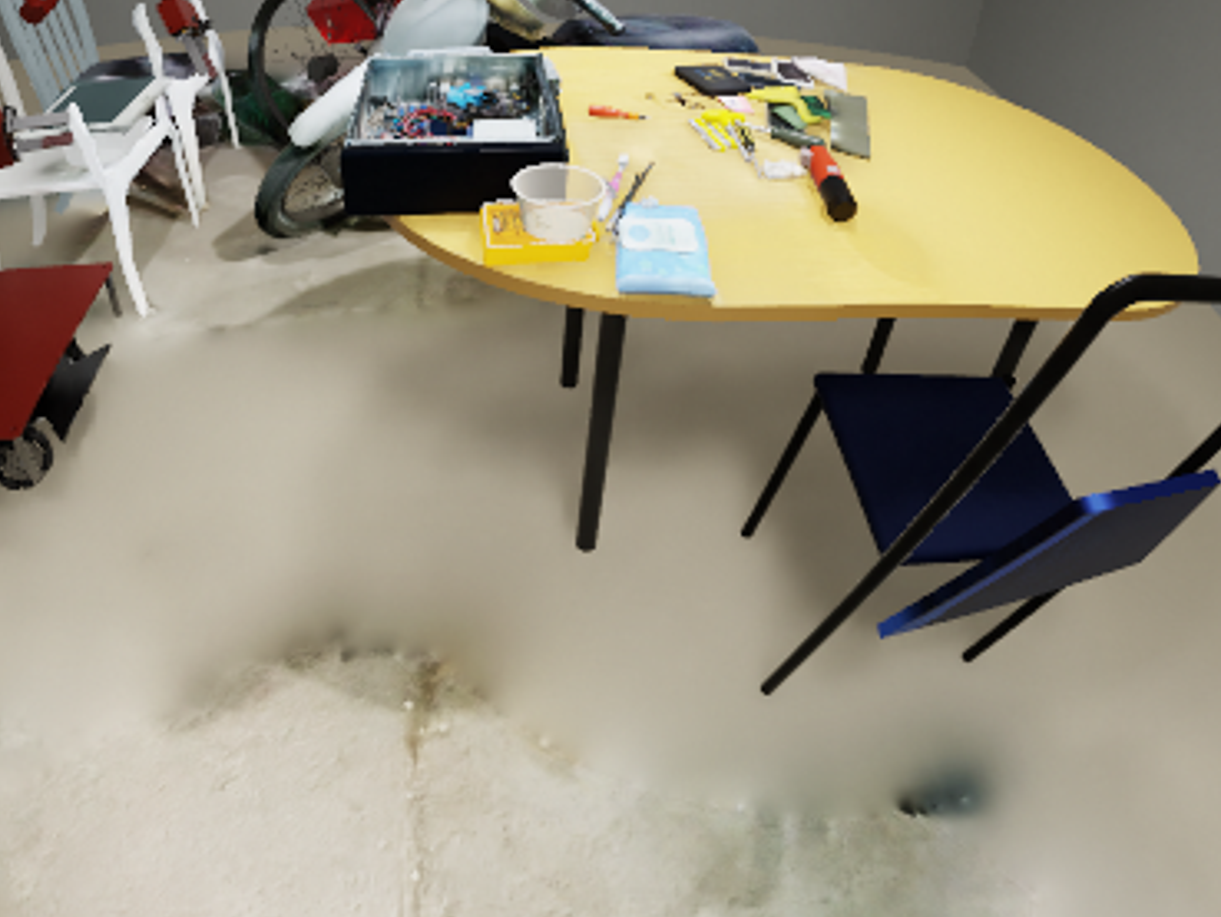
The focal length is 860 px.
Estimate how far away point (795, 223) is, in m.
1.118
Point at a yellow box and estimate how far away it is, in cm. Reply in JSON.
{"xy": [511, 246], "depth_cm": 97.5}
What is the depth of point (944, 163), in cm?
133.2
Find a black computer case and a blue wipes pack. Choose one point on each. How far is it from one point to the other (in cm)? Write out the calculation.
Black computer case: pixel (368, 153), depth ~ 99.6 cm
Blue wipes pack: pixel (643, 266), depth ~ 95.8 cm
Gap across the image ~ 36.4 cm
Depth gap = 99.6 - 95.8 = 3.8 cm
Straight-line distance = sqrt(gap across the image**2 + depth gap**2) = sqrt(36.4**2 + 3.8**2) = 36.6 cm
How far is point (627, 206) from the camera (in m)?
1.076
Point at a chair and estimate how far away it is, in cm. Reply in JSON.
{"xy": [1067, 352], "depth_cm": 68.3}
